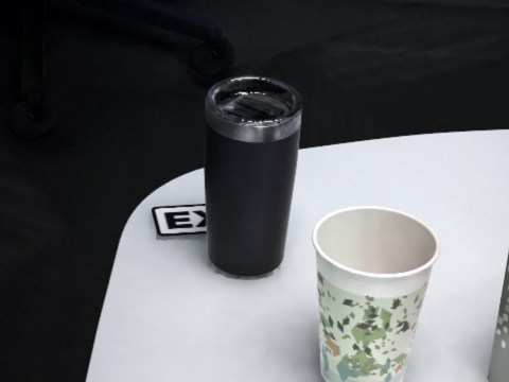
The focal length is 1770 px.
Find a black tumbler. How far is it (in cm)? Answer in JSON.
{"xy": [245, 203], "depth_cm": 131.9}
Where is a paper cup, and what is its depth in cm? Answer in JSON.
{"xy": [378, 324], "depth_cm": 120.9}
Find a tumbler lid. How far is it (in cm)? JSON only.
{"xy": [255, 105], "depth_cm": 131.2}
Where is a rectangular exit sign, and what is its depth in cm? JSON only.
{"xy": [191, 220], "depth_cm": 142.0}
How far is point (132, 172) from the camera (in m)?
2.79
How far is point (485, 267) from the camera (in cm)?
140.4
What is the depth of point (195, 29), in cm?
304.3
